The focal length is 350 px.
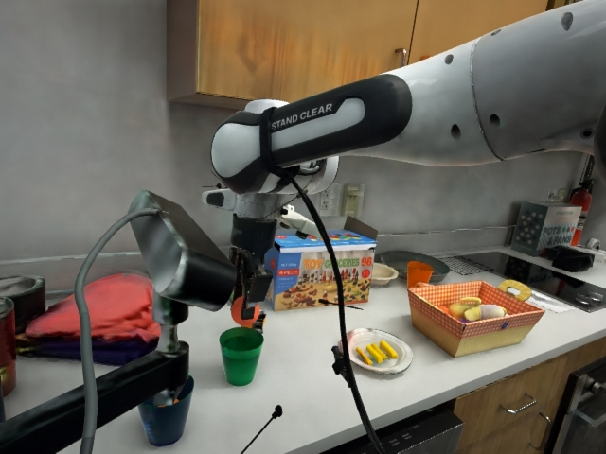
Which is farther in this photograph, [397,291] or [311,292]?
[397,291]

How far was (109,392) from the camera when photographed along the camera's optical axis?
228mm

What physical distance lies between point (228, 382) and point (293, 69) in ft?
1.921

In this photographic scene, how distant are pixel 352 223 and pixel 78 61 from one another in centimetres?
80.2

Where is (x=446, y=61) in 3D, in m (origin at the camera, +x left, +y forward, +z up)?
(-0.123, 0.304, 0.142)

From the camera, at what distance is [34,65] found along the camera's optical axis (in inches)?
29.39

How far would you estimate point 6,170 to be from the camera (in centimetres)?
77.1

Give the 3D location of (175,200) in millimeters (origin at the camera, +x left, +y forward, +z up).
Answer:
(344, 960, 70)

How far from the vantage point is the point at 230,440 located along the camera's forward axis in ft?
1.723

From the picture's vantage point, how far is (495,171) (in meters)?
1.593

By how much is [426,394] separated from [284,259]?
42.2 cm

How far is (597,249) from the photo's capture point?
170.7 centimetres

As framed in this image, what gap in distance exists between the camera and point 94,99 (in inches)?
31.97

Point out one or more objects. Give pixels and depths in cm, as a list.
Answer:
- green cup [234,347]: 67.5 cm
- checkered container [471,333]: 75.3 cm
- orange-red toy fruit [238,309]: 60.5 cm
- white paper [538,299]: 114.9 cm

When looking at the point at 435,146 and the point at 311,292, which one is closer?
the point at 435,146

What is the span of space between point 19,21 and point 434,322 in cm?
108.7

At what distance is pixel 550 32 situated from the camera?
0.813 ft

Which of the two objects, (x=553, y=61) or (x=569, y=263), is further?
(x=569, y=263)
